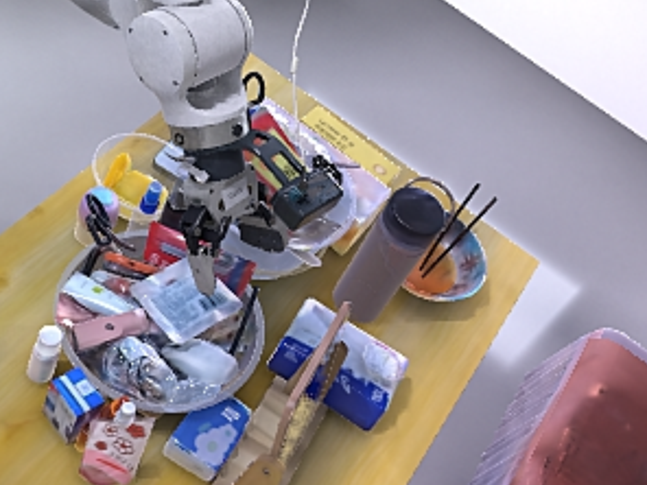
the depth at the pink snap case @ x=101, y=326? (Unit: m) 1.13 m
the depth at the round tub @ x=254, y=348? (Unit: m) 1.23 m
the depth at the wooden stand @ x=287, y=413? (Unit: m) 1.00 m
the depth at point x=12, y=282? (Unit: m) 1.24 m
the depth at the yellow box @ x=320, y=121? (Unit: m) 1.50 m
